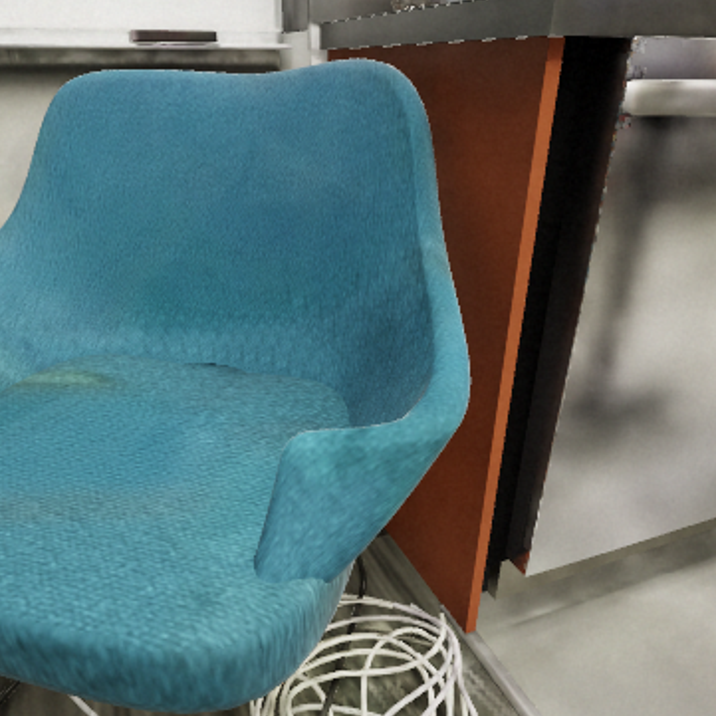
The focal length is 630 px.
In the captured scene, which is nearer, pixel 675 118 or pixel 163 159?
pixel 675 118

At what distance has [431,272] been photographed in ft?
2.377

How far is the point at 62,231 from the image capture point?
0.941 m

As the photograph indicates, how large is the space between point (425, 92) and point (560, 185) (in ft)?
0.767

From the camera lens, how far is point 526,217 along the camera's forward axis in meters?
0.724

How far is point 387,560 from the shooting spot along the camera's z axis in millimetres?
1141

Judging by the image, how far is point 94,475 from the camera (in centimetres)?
65.2

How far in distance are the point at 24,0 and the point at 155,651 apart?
1061mm

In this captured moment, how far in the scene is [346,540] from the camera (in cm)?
55.0

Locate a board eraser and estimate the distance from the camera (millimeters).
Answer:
[175, 36], 1116 millimeters

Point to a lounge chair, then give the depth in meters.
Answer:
(229, 280), 0.951 meters

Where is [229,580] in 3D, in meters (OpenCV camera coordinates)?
(-0.112, 0.194, 0.530)

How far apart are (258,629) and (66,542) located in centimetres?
20.6

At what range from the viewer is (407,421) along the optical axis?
1.834 feet

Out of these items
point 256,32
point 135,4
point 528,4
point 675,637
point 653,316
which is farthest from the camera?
point 256,32

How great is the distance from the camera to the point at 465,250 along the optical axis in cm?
83.8

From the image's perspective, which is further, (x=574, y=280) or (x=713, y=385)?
(x=713, y=385)

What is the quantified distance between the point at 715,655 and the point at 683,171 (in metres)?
0.726

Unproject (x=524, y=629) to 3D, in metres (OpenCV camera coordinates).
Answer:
(0.269, 0.441, 1.000)
